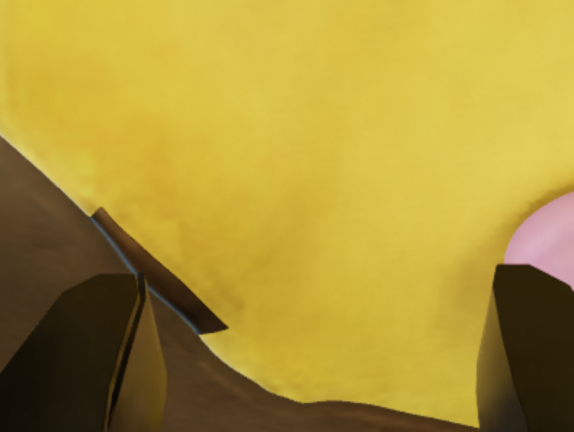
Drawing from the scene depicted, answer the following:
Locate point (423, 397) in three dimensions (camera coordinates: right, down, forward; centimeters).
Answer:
(3.8, 5.1, 22.2)

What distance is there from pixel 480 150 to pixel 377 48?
3.3 cm

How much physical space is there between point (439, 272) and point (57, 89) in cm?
9.6

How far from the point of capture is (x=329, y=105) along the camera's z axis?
0.540 feet

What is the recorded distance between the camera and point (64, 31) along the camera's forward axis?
152mm

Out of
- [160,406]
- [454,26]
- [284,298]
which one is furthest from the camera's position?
[284,298]

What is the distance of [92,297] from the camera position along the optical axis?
0.383 feet

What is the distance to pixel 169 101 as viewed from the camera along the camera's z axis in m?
0.163

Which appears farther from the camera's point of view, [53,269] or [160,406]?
[53,269]

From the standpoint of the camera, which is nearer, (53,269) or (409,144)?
(409,144)

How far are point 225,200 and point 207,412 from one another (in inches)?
3.33

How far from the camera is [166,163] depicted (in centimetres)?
16.7

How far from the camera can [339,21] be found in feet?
0.502

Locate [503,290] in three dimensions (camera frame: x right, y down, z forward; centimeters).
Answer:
(3.1, 1.1, 11.3)

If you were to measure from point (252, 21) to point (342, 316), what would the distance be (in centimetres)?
7.8

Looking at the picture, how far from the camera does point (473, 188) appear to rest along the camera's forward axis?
176mm

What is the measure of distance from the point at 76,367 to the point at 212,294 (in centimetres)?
8.0

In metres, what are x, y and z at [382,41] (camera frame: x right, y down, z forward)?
(0.019, -0.034, 0.155)

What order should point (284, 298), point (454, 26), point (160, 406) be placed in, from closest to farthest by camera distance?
1. point (160, 406)
2. point (454, 26)
3. point (284, 298)

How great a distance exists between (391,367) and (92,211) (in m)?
0.090

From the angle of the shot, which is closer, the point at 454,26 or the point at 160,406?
the point at 160,406

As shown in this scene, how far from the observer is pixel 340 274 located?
192 millimetres

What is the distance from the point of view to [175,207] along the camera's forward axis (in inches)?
6.76
